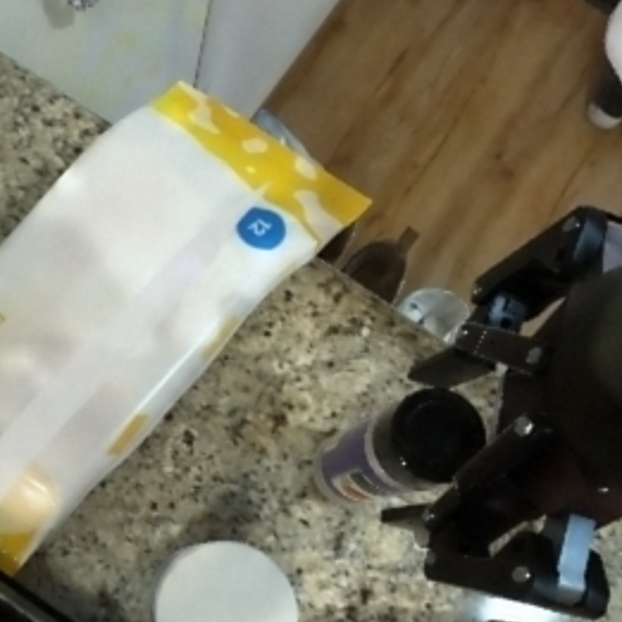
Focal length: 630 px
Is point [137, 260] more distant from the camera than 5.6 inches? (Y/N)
Y.
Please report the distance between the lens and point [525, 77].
About 69.7 inches.
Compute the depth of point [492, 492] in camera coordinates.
About 9.9 inches.
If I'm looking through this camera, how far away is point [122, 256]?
About 13.5 inches.
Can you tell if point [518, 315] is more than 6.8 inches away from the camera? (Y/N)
Y.
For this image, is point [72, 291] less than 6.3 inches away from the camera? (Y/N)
N.
